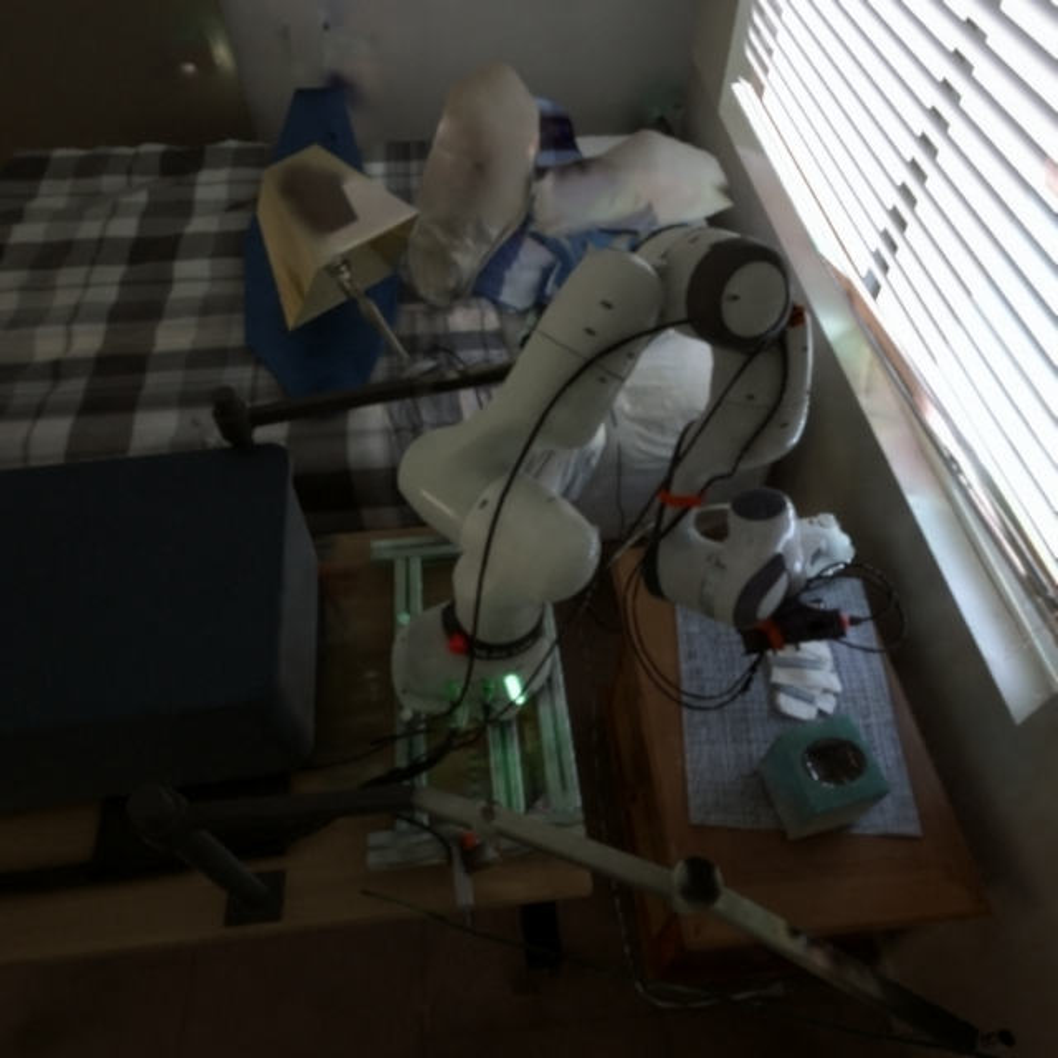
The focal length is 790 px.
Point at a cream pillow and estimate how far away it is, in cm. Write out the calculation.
Pixel: (458, 238)
Endpoints: (444, 305), (508, 66)
Span in the image = √((508 - 444)² + (305 - 66)²) = 247 px
Real span ≈ 51.5 cm
Distance = focal length × real span / span in the image = 790 × 51.5 / 247 = 164.7 cm
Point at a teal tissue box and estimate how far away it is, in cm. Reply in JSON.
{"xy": [829, 791], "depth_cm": 103.9}
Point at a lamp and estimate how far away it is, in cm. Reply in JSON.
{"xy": [316, 237], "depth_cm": 134.9}
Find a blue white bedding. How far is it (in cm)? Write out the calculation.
Pixel: (513, 270)
Endpoints: (499, 309), (537, 241)
Span in the image = √((537 - 499)² + (309 - 241)²) = 78 px
Real span ≈ 17.2 cm
Distance = focal length × real span / span in the image = 790 × 17.2 / 78 = 174.2 cm
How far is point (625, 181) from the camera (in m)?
1.725
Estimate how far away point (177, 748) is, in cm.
95.3
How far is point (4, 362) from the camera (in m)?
1.689
